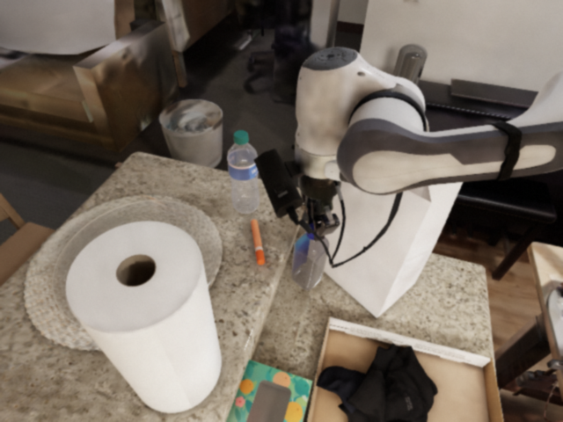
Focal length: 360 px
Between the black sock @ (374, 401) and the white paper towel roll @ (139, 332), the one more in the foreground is the white paper towel roll.
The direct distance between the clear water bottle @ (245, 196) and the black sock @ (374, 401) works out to 46.7 cm.
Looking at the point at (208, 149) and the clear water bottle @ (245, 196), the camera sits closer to the clear water bottle @ (245, 196).
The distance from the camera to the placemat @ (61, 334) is 62.8 cm.
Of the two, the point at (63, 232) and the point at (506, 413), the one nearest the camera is the point at (63, 232).
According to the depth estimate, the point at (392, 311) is 81.4 cm from the camera.
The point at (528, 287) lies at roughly 188.7 cm from the camera.
